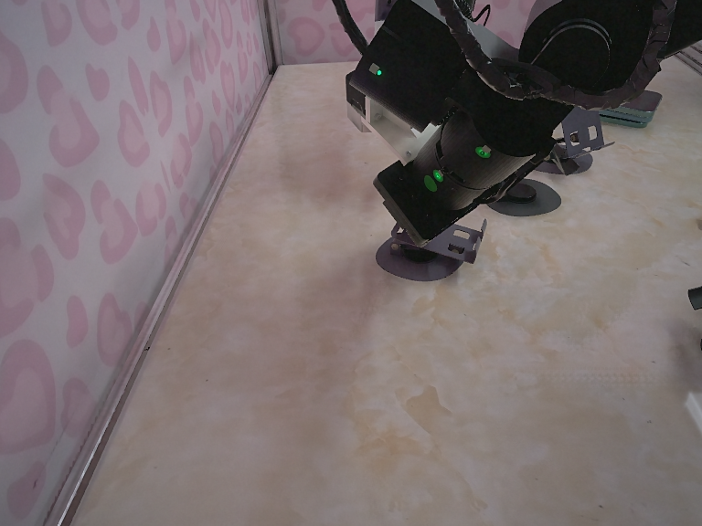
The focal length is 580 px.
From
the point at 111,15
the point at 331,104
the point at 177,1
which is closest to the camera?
the point at 111,15

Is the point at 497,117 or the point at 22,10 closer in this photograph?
the point at 497,117

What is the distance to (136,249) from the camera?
54.0cm

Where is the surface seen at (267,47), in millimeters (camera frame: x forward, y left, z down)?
(1109, 160, -414)

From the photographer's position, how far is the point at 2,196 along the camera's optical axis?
1.179 ft

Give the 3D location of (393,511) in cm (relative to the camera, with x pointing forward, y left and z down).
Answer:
(35.0, -2.6, 15.0)

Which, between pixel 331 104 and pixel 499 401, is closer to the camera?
pixel 499 401

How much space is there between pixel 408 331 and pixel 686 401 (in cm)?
20.5

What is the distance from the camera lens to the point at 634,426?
0.39 metres

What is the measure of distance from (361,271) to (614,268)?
233 millimetres

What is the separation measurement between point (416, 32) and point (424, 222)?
0.482 ft

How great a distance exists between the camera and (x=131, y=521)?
355 mm

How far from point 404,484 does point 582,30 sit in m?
0.28

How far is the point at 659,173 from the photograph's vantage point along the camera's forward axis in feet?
2.21

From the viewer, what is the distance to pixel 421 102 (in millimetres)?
364

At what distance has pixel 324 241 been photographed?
0.60 meters

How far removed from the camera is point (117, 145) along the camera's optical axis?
51.3 centimetres

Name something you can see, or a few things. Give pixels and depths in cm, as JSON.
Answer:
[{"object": "phone stand", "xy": [404, 255], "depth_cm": 56.2}]
